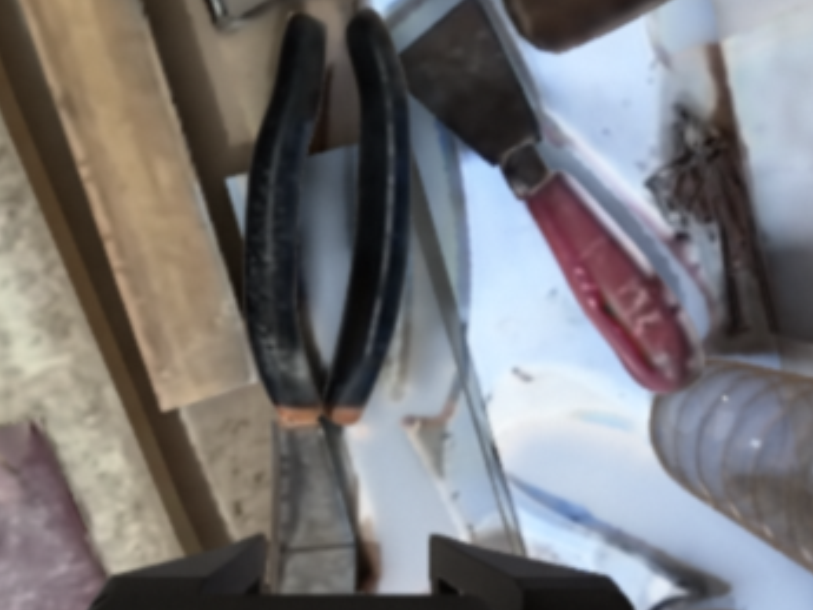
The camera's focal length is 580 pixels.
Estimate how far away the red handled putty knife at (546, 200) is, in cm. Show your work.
Real size ≈ 17.1 cm
Edge pixels: (432, 26), (672, 390)
Size in pixels = √((672 − 432)² + (390 − 26)²) = 436 px
Distance from the camera = focal length × real size ÷ size in pixels = 580 × 17.1 ÷ 436 = 22.7 cm
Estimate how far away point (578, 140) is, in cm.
23.9
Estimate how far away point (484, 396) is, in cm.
24.4
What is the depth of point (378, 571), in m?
0.249
